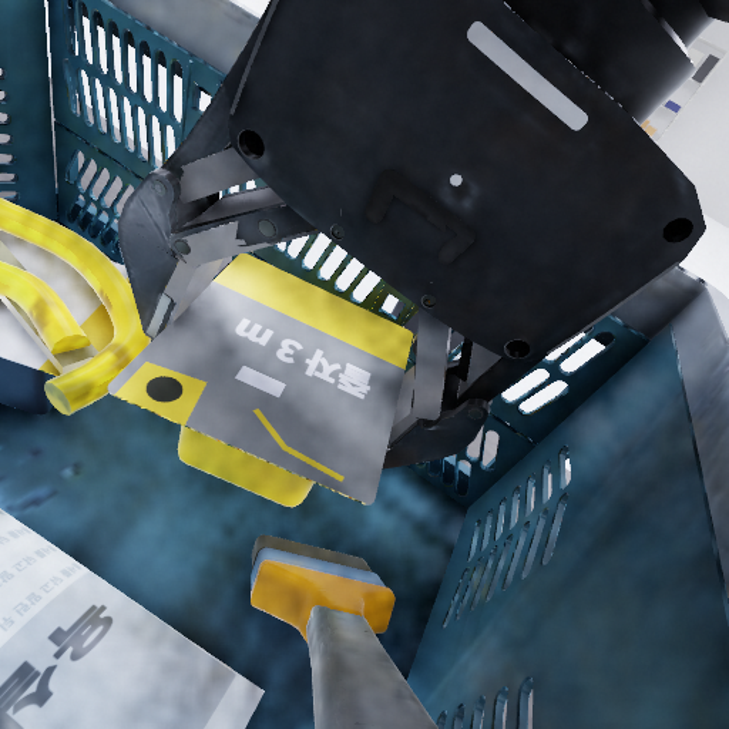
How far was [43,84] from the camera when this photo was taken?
0.212 metres

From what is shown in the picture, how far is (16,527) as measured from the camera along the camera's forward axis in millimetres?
133

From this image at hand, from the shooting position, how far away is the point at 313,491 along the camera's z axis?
207mm

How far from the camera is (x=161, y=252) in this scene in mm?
123

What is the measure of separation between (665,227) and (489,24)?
4.4cm

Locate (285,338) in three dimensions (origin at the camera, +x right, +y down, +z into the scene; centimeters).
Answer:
(-2.7, -0.9, 15.6)

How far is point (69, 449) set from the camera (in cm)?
17.8

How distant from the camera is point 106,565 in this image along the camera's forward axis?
0.156 meters

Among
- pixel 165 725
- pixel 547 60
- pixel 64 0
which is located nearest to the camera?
pixel 547 60

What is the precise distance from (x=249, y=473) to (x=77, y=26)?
20.4 centimetres

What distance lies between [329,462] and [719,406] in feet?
0.308

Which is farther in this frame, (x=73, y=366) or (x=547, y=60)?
(x=73, y=366)

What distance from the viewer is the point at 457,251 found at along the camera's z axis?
0.089 metres

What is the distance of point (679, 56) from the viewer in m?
0.070

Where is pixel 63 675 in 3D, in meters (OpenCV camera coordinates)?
(-0.076, 0.079, 0.116)

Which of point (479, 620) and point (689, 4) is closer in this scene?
point (689, 4)

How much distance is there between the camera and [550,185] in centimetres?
7.7

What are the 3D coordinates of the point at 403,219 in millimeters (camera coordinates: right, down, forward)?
(7, -27, 87)

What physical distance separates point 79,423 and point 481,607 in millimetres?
168

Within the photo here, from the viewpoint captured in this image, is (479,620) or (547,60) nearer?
(547,60)

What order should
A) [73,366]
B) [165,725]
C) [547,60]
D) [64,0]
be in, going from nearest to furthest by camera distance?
1. [547,60]
2. [165,725]
3. [73,366]
4. [64,0]

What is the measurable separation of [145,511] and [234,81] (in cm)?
15.0
